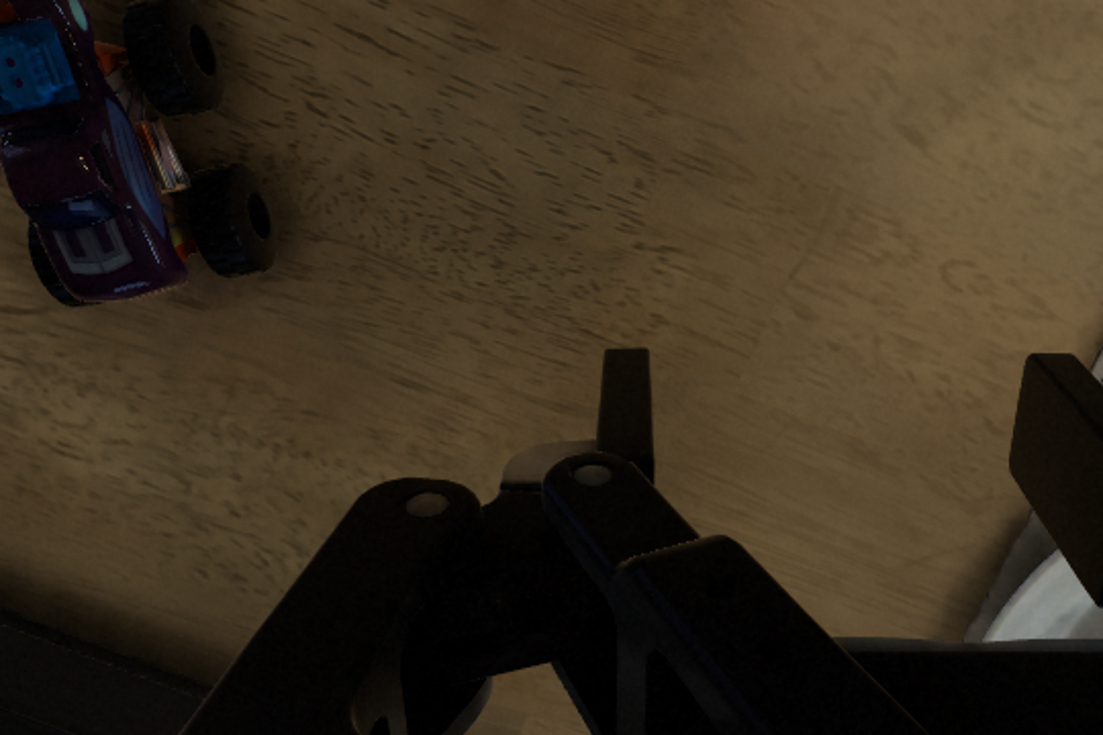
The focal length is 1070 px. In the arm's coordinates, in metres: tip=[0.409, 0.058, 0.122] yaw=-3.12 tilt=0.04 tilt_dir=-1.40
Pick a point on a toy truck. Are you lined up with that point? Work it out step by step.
Toy truck: pixel (58, 115)
Where the gripper would land: (755, 216)
Offset right in the picture ≈ -0.153 m
Offset up in the picture ≈ 0.033 m
Picture right, in the arm's axes = (cos(yaw), sin(yaw)) = (cos(-3.12), sin(-3.12)) = (-1.000, -0.022)
Picture up, in the arm's axes = (-sin(yaw), cos(yaw)) = (0.022, -1.000)
Move = offset right × picture right + offset up × picture up = -0.153 × (-1.000, -0.022) + 0.033 × (0.022, -1.000) = (0.154, -0.030) m
Target = tip + move = (0.409, 0.058) + (0.154, -0.030) = (0.563, 0.028) m
Length of the move = √(0.154² + (-0.030)²) = 0.157 m
Lined up (within 0.02 m)? 0.157 ≥ 0.02, so no
